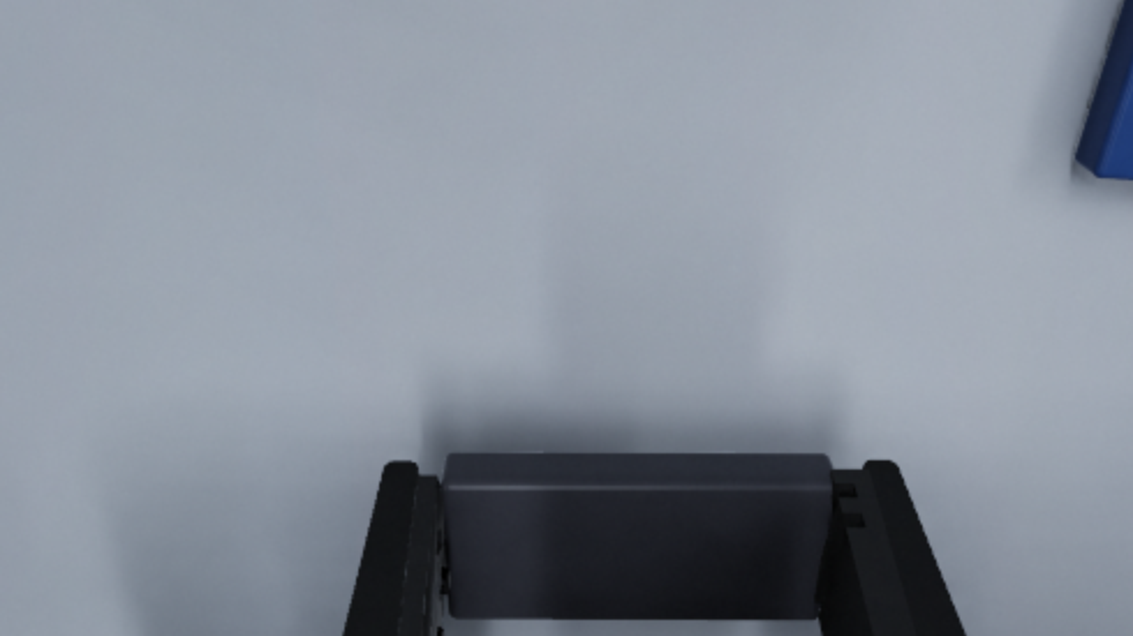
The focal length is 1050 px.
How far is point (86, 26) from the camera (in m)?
0.118
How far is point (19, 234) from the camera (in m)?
0.131
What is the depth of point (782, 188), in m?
0.127
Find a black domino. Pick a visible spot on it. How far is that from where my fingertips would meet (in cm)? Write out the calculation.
Where the fingertips would meet: pixel (637, 513), depth ~ 11.8 cm
Black domino: pixel (754, 540), depth ~ 11.5 cm
Ahead = object depth - fingertip depth = 11.5 - 11.8 = -0.3 cm
Right of the fingertips ~ 1.3 cm
Down from the fingertips ~ 0.3 cm
Distance = sqrt(ahead**2 + right**2 + down**2) = sqrt((-0.3)**2 + 1.3**2 + 0.3**2) = 1.4 cm
